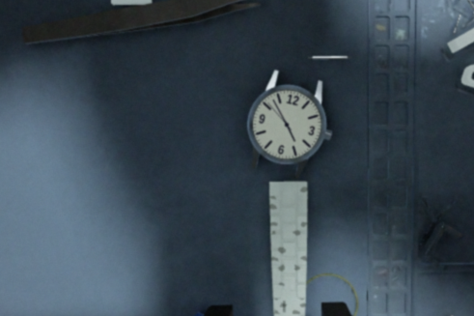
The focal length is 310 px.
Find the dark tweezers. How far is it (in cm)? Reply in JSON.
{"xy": [153, 11], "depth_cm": 13.5}
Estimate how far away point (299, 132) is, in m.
0.135
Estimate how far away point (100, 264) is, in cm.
14.9
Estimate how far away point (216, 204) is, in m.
0.146
